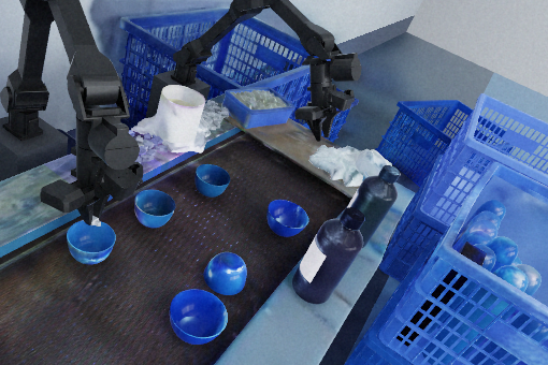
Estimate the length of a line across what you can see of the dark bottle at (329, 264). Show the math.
Physical span ~ 8.3 cm
Opposite edges: (307, 251), (345, 273)
Span in pixels = sqrt((345 - 307)**2 + (273 - 251)**2) = 44 px
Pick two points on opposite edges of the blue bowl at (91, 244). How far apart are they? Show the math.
Physical span ~ 8.6 cm
Opposite edges: (67, 242), (114, 242)
Span in pixels = 114 - 67 = 47 px
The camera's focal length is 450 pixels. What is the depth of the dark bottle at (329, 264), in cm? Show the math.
Depth = focal length * physical span / span in pixels = 450 * 8.3 / 44 = 84.9 cm
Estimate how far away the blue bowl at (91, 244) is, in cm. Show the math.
Depth = focal length * physical span / span in pixels = 450 * 8.6 / 47 = 82.3 cm
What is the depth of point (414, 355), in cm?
139.4
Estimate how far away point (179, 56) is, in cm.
145.0
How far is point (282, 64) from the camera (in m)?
2.312
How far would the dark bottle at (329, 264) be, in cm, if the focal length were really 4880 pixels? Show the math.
Depth = focal length * physical span / span in pixels = 4880 * 8.3 / 44 = 920.5 cm
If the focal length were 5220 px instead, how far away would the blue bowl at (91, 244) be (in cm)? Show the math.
Depth = focal length * physical span / span in pixels = 5220 * 8.6 / 47 = 955.1 cm
